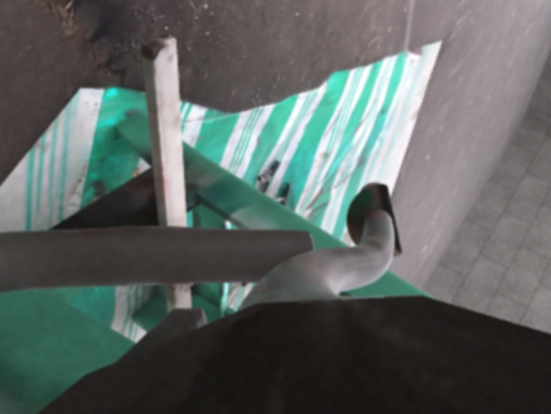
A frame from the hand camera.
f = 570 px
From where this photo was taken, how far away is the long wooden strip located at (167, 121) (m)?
About 0.459 meters.
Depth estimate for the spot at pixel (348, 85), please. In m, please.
About 1.089 meters.
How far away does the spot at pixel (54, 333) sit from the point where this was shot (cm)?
About 42.5 centimeters.
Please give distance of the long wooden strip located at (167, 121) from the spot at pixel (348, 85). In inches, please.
About 27.1 inches.
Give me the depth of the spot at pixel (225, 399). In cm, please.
About 9.8 centimeters.
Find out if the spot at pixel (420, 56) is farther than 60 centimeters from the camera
Yes.
